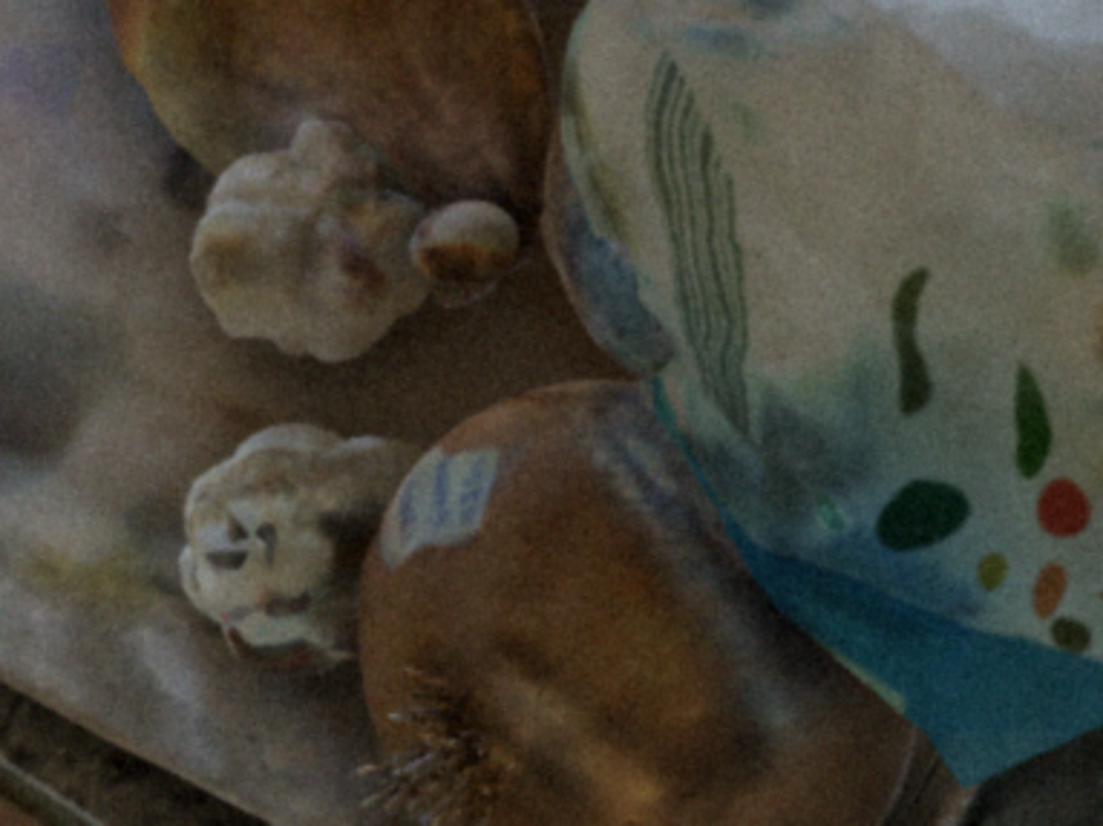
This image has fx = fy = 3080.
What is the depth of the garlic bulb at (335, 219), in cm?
51.3
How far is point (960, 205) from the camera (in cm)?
42.6
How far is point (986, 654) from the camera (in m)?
0.427
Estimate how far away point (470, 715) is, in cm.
45.7
